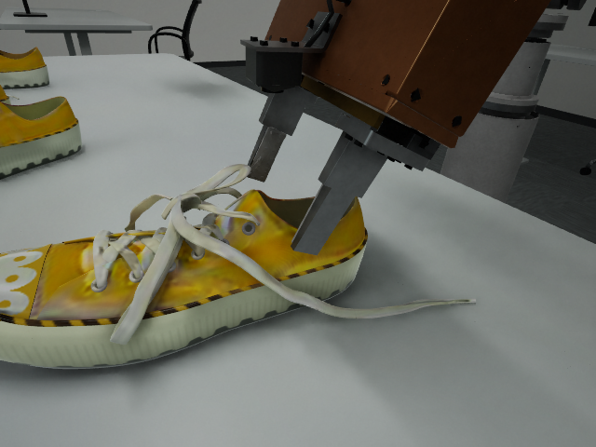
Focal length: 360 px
[request] Estimate how far from the lens the spot at (308, 263) is. Report lengths in mm. Leave out the unit.
[reply] 221
[request] The spot at (317, 169) is how far from the camera, in mm? Leave out the unit.
[reply] 439
[request] Kindly provide the distance between the spot at (272, 65) and the spot at (308, 263). Report lengths in mm. Leave out the unit.
[reply] 113
[request] Could you check if the spot at (202, 408) is closer to the camera than 300 millimeters?
[reply] yes
[request] So how far away from us is the spot at (272, 65) in this picture, in mm? Leave out the unit.
[reply] 172
[request] Looking at this photo, what's the depth of the spot at (590, 281), in mm? Leave out the unit.
[reply] 282
[request] Which is farther away in this picture, the spot at (241, 381) or the spot at (437, 297)?
[reply] spot at (437, 297)
